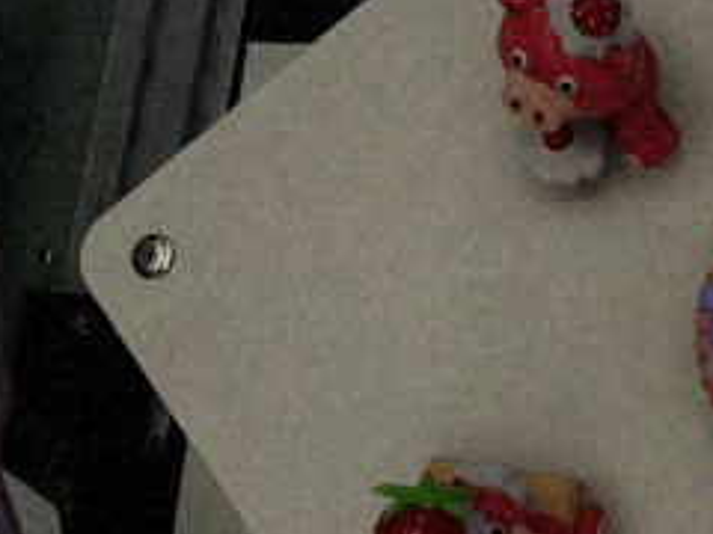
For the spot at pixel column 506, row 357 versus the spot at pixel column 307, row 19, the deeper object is the spot at pixel column 307, row 19.
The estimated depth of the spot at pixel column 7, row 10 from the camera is 980mm.
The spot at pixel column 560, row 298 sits 488mm from the camera.
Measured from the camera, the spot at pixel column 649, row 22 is 497mm away.
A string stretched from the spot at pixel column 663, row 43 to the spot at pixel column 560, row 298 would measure 72mm.
